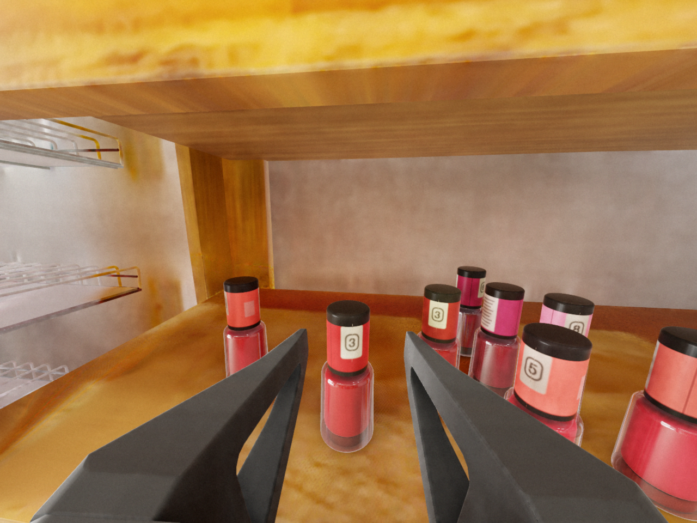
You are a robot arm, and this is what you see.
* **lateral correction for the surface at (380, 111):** right
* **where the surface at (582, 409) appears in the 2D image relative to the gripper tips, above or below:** below
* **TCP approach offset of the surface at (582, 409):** 1.1 inches
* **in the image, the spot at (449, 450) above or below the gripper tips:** below
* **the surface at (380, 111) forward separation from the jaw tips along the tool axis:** 5.0 inches
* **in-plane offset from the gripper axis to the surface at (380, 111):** right: 0.6 inches, then up: 4.1 inches
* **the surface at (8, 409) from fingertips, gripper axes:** left: 8.3 inches, then down: 2.6 inches, then forward: 0.2 inches
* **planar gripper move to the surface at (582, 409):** right: 5.7 inches, then down: 2.8 inches
